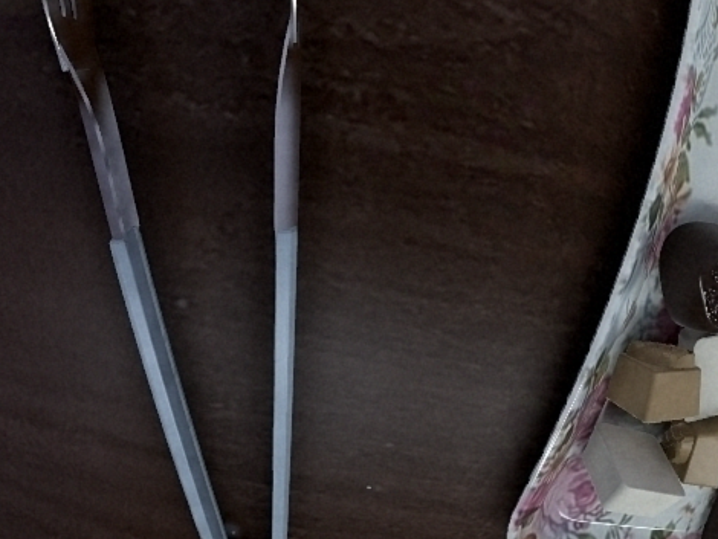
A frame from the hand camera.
Estimate the real-world distance between point (x=356, y=217) and the light brown chocolate @ (x=660, y=391).
a) 19.0 centimetres
b) 4.8 centimetres
c) 9.5 centimetres
c
What is the depth value of the light brown chocolate @ (x=660, y=391)?
a) 14.5 centimetres
b) 6.9 centimetres
a
What distance is point (x=460, y=324) from the camera at?
a) 16.4 centimetres
b) 23.6 centimetres
a
From where this photo was taken, how far away is point (x=384, y=150)?
a) 14.9 centimetres
b) 3.1 centimetres
c) 5.2 centimetres
d) 8.8 centimetres
a
